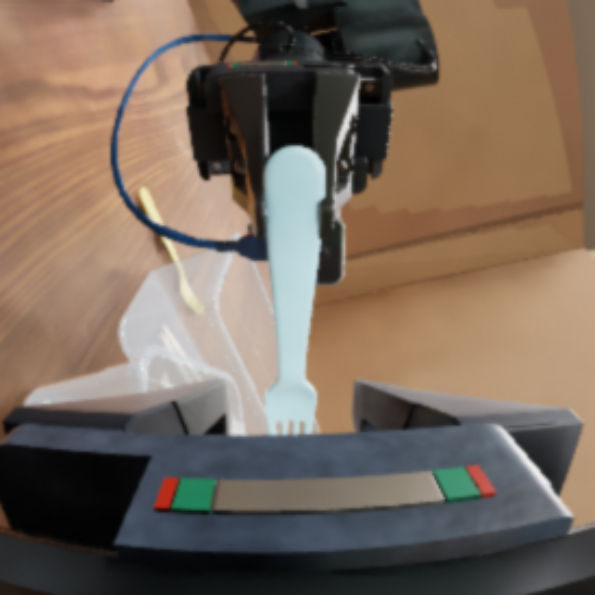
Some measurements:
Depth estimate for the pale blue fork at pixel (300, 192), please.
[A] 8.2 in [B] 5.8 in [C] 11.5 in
B
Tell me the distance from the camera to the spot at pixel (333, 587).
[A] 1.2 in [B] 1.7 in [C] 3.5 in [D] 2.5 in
A
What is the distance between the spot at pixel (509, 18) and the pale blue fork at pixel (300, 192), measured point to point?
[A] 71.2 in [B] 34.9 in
B
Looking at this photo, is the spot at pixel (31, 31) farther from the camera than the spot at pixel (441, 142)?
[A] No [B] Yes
A
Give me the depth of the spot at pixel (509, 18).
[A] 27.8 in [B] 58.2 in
A
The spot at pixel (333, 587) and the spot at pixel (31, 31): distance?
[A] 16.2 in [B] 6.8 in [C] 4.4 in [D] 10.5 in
A
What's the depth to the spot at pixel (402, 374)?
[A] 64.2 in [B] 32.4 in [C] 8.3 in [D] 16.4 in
B
